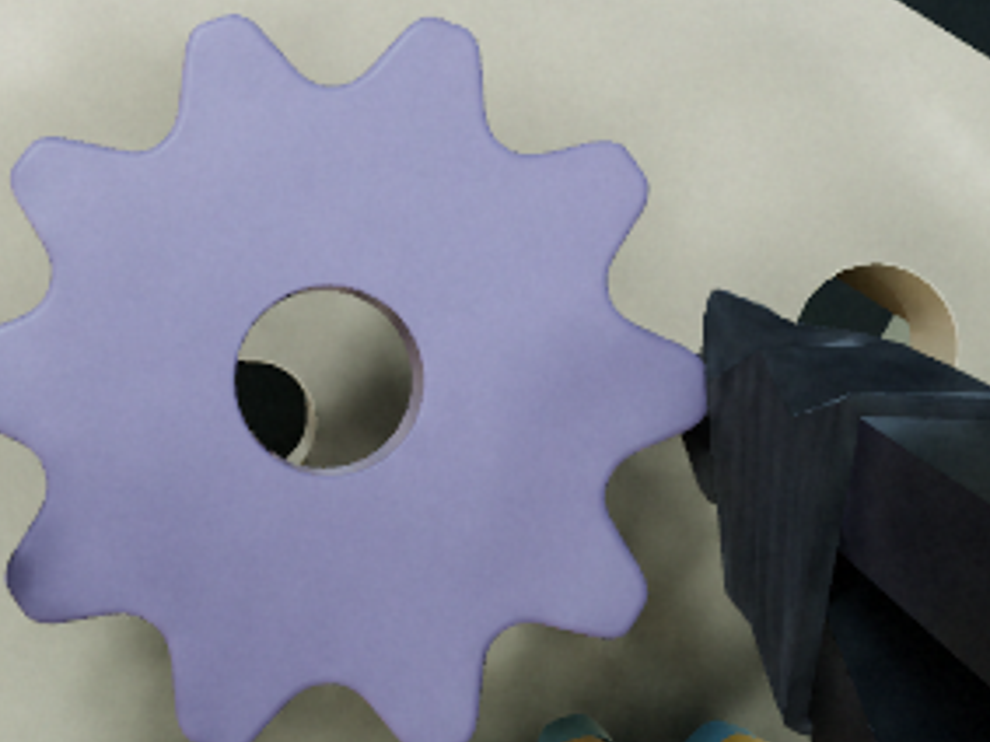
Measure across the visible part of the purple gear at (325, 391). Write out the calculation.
Actual span ≈ 4.2 cm
Endpoints: (325, 84), (325, 686)
Apparent span = 686 − 84 = 602 px
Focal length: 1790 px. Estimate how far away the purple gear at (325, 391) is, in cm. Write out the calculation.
Distance = focal length × actual span ÷ apparent span = 1790 × 4.2 ÷ 602 = 12.5 cm
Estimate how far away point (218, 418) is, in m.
0.126
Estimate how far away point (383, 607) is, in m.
0.125
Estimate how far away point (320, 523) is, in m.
0.126
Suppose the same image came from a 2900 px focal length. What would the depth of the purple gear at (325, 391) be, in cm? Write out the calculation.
Distance = focal length × actual span ÷ apparent span = 2900 × 4.2 ÷ 602 = 20.2 cm
